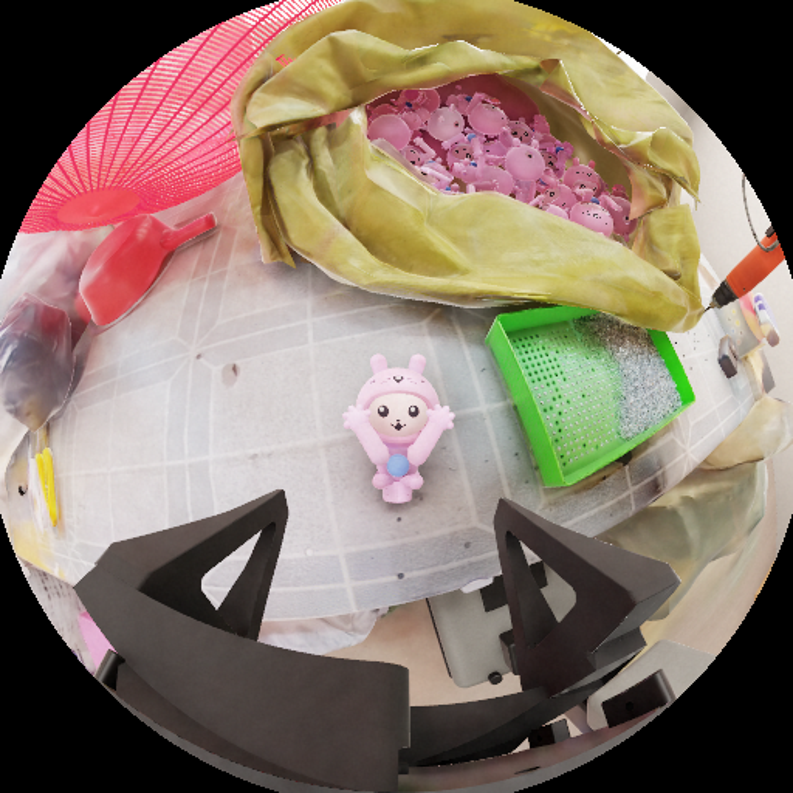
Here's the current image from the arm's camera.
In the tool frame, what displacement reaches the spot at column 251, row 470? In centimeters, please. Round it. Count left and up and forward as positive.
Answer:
[+12, -5, +9]
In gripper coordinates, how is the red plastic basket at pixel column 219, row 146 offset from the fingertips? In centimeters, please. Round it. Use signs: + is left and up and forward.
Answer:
[+21, +29, +19]
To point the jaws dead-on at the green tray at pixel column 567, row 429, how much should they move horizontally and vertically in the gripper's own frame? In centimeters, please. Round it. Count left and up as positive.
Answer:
[-15, -2]
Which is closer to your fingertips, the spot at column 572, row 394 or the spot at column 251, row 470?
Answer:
spot at column 251, row 470
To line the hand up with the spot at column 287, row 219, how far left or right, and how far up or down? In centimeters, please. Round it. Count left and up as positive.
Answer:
[+10, +17]
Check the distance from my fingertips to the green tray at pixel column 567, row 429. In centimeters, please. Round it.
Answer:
19
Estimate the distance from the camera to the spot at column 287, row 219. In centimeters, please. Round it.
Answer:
22
